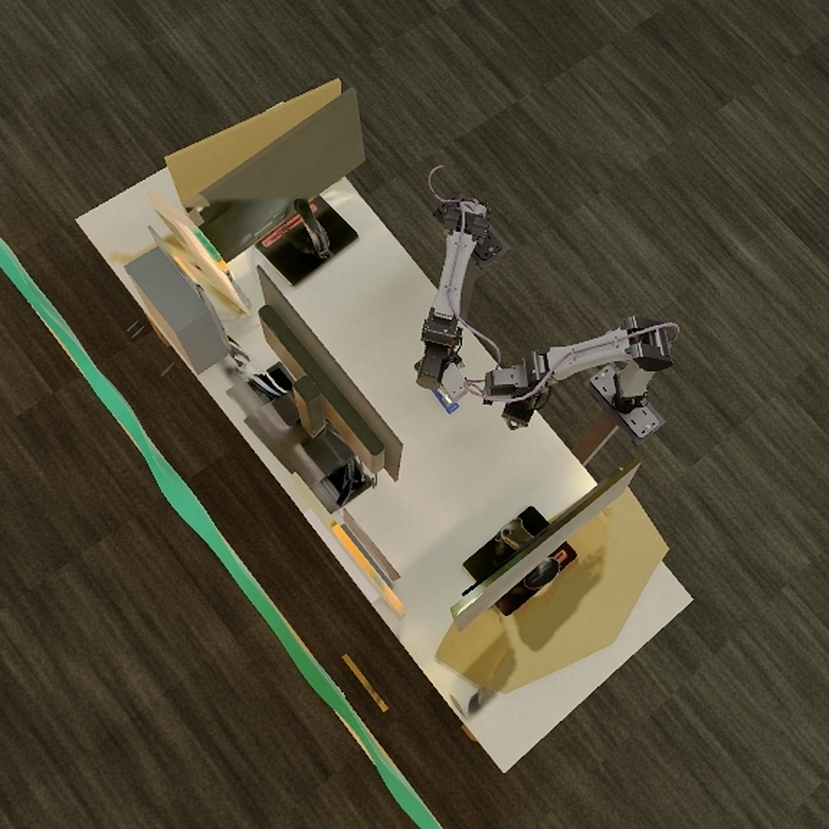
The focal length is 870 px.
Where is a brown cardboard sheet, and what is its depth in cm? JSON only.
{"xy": [576, 632], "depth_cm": 205.2}
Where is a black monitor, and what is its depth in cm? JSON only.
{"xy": [272, 193], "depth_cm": 205.3}
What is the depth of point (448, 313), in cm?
188.4
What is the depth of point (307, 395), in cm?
184.1
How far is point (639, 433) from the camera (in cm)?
218.9
